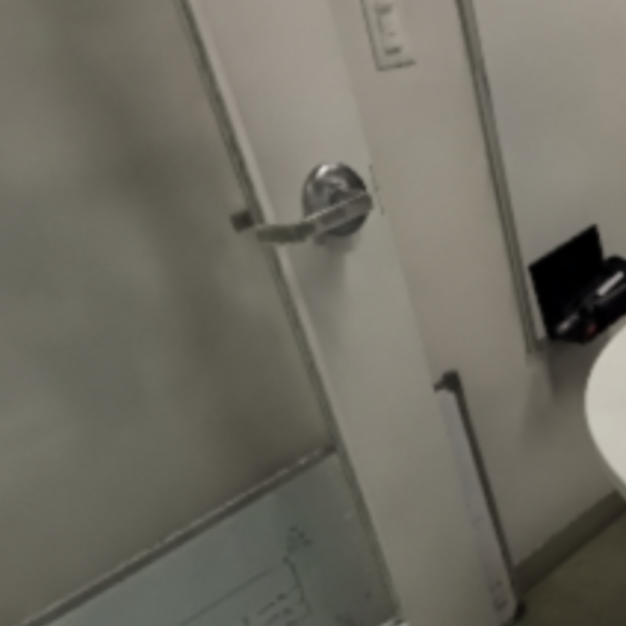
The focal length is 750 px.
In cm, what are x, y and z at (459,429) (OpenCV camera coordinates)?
(27.7, 22.2, 139.4)

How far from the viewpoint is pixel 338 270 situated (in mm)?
1032

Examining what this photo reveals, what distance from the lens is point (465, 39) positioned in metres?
1.32

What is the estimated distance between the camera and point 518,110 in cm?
137.8

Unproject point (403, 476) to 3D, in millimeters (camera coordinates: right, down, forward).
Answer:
(135, 250, 1116)

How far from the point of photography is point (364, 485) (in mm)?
1086

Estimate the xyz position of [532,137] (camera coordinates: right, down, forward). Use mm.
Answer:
(409, -320, 1401)

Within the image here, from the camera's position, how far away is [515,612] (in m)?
1.48

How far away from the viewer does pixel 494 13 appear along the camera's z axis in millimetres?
1332

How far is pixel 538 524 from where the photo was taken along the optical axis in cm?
154.6

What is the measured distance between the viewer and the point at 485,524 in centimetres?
143.4

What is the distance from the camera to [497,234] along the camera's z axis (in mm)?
1402
